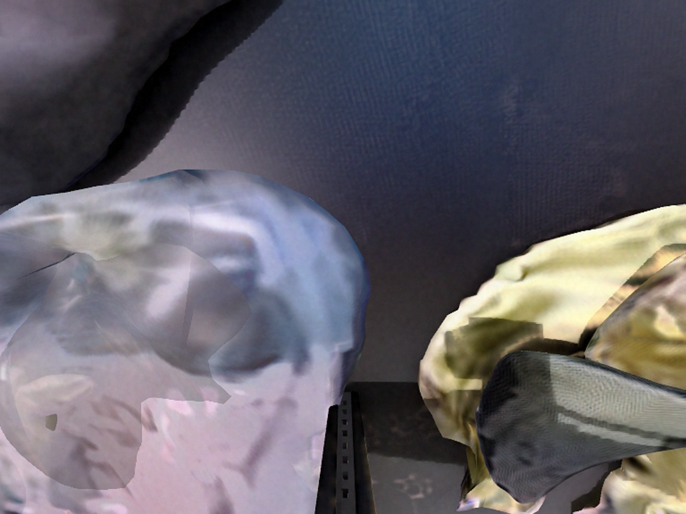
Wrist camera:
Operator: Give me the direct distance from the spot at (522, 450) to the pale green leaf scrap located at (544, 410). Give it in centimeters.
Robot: 2.1 cm.
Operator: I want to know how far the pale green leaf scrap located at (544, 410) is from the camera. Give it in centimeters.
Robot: 7.1 cm.
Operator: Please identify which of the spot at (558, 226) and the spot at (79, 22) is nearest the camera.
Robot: The spot at (79, 22).
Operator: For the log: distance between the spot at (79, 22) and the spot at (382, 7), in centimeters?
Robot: 8.1 cm.
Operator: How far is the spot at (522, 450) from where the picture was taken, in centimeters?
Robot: 7.7 cm.
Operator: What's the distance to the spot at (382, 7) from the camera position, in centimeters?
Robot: 6.2 cm.
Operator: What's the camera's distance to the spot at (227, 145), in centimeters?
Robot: 7.1 cm.
